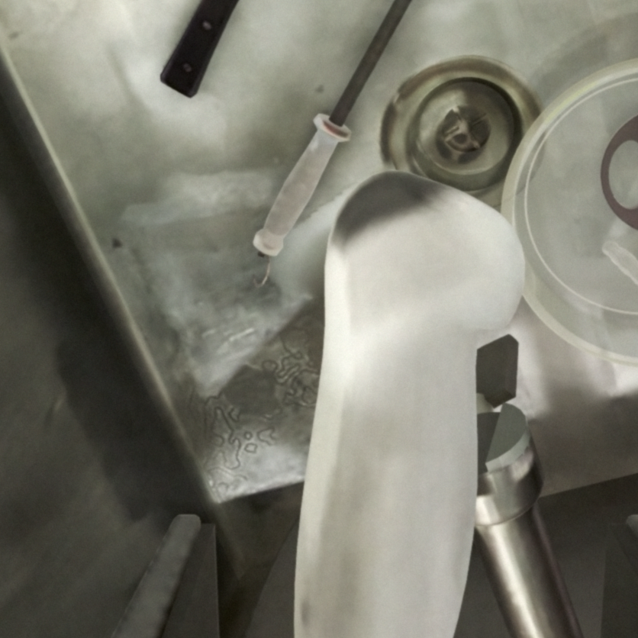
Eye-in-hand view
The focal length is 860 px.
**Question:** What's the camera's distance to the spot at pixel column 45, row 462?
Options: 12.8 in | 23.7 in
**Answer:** 23.7 in

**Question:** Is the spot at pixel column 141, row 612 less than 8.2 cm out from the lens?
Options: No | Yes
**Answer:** No

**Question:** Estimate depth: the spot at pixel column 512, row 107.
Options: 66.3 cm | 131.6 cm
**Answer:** 66.3 cm

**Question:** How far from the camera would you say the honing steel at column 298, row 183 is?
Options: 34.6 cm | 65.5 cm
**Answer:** 65.5 cm

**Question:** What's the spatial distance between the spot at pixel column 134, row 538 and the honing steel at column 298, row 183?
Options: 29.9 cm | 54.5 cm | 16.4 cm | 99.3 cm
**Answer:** 29.9 cm

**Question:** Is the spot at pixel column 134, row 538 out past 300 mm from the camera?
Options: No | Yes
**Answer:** Yes

